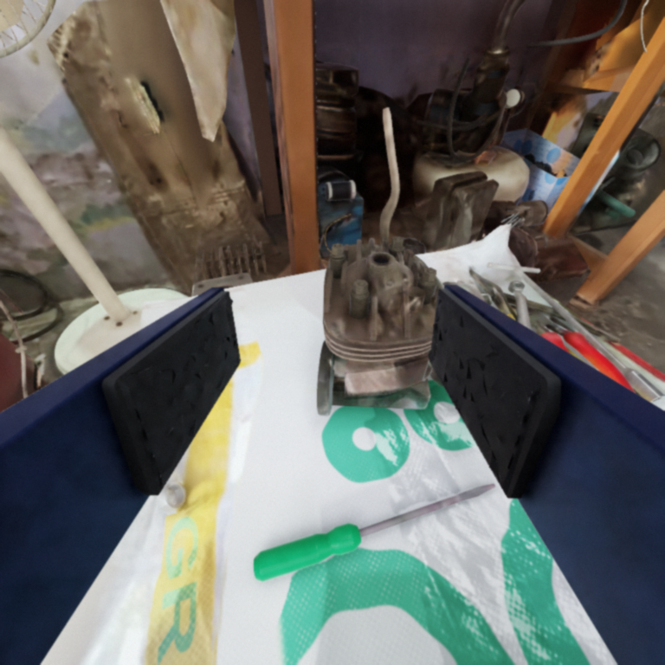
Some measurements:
Camera distance of the grey engine block near (x=361, y=280)? Give it in centimeters. Just the number. Answer: 23
closer one? pixel (x=136, y=485) / pixel (x=180, y=11) Answer: pixel (x=136, y=485)
At what distance from the camera does the green screwdriver near (x=350, y=537) appear? Give it in centimeters. Just the number. Answer: 23
Check the photo: how much farther is pixel (x=319, y=550) than pixel (x=1, y=485)? Give it in centimeters. Just the number. Answer: 20
Estimate the distance from the camera to the dark machinery near (x=479, y=123). Give it in centimeters. Just the number. Answer: 66
What is the depth value of pixel (x=416, y=251)? Give it in centimeters. Just the number. Answer: 70
